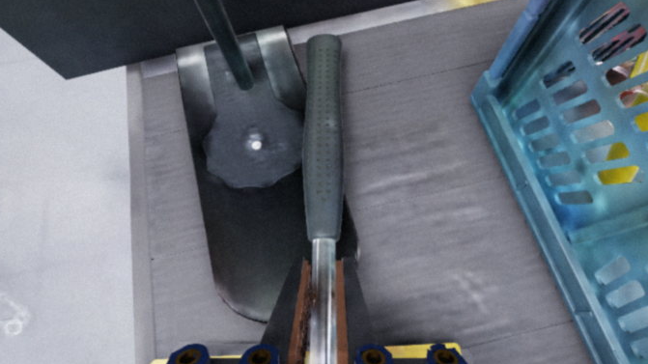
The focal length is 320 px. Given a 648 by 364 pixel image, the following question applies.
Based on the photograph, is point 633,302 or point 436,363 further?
point 633,302

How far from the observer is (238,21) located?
0.217m

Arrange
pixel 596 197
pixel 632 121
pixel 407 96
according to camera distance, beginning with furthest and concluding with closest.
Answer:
pixel 407 96
pixel 596 197
pixel 632 121

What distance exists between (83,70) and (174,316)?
0.179 meters

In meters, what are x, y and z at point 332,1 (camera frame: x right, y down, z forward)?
(0.006, -0.123, 0.217)

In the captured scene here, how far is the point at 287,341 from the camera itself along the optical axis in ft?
0.316

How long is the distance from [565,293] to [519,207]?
4.6cm

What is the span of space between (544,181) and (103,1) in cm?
25.9

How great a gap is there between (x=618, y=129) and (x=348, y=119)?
0.130 metres

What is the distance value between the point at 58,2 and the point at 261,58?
11.2 centimetres

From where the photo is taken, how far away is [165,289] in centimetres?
17.8

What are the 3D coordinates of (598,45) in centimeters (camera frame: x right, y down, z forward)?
(10.0, -5.0, 11.4)

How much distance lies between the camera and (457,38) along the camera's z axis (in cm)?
21.9

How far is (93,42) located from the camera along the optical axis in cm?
20.8

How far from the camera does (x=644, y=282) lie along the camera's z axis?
0.395 feet

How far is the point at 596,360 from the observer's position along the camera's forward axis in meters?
0.147

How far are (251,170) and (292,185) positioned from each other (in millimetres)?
25

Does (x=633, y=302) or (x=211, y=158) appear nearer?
(x=633, y=302)

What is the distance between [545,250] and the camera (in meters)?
0.164

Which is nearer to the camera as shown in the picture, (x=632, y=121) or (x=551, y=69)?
(x=632, y=121)

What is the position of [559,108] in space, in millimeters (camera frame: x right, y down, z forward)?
(104, -32, 139)

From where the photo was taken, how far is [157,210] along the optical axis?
0.193 metres

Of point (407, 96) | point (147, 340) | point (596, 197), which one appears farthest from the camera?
point (407, 96)
